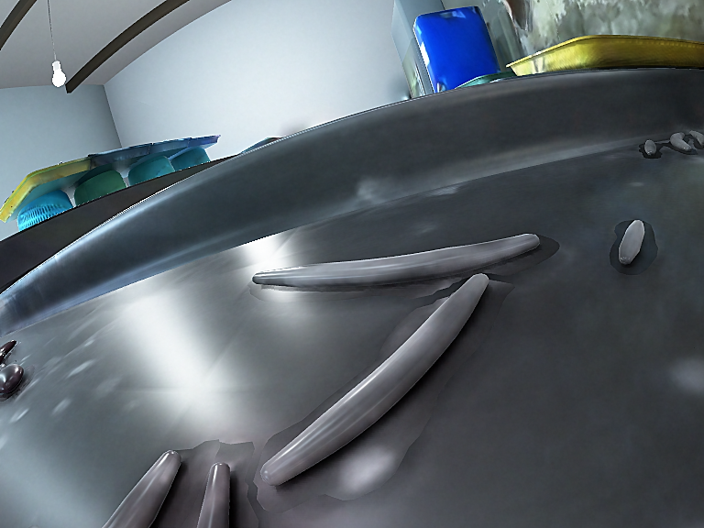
The camera sees the small dark scrap at (7,381) at a depth of 3.1 inches.
Seen from the camera, the thin grey strip at (346,283) lies further off than the spot at (126,501) by about 1.9 inches.
Of the spot at (84,192) and the spot at (421,282), the one sitting further away is the spot at (84,192).
The straight-line distance between the spot at (421,282) and the thin grey strip at (346,283) is 0.7 inches.
The spot at (421,425) is at a depth of 1.4 inches.
How much farther the spot at (116,188) is than the spot at (428,354) from the camera: 39.3 inches.
The spot at (125,508) has a depth from the camera of 1.1 inches.
